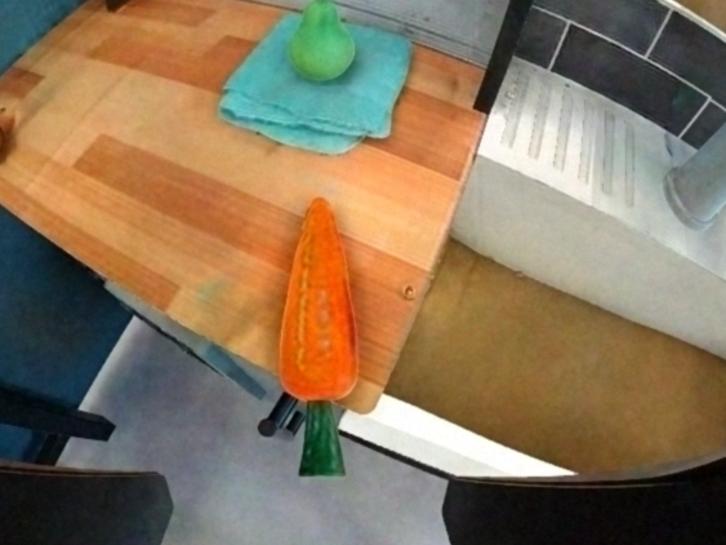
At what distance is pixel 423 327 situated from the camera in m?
0.296

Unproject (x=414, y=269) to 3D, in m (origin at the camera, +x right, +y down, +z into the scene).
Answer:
(0.025, -0.001, 0.207)

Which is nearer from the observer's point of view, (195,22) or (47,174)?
(47,174)

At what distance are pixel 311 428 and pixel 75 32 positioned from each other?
0.376m

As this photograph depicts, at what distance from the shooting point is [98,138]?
22.6 centimetres

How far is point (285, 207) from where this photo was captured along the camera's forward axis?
0.705 feet

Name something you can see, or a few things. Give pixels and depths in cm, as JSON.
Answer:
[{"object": "green pear", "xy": [311, 53], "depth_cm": 21.9}, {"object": "orange carrot", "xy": [316, 337], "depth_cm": 15.8}]

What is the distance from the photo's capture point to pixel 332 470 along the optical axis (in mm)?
142

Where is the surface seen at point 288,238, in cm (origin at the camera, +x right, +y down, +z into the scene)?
(-3.7, -1.7, 20.8)

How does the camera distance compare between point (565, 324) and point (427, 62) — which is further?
point (565, 324)

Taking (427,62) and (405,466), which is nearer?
(427,62)

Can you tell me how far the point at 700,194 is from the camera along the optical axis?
217mm

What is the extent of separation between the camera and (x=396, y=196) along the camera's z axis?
0.223m

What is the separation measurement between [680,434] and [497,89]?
30.3 cm

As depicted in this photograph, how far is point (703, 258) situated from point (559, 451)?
0.166 metres

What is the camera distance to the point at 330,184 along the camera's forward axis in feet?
0.732

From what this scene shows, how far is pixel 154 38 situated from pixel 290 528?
2.227 ft

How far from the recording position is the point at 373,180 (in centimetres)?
22.6
